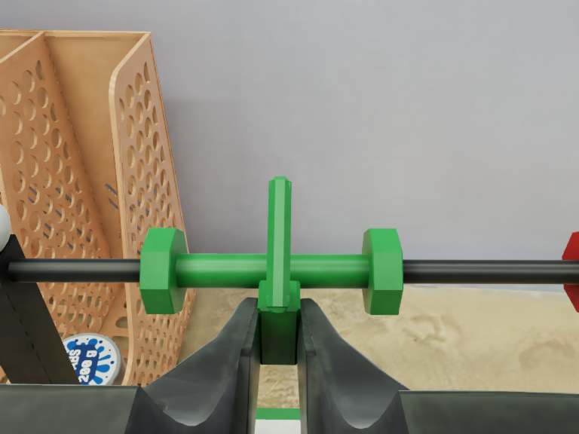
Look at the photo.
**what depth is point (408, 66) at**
~447 mm

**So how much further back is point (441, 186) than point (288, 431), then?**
~292 mm

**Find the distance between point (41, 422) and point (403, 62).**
~450 mm

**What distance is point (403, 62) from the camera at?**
~445 mm

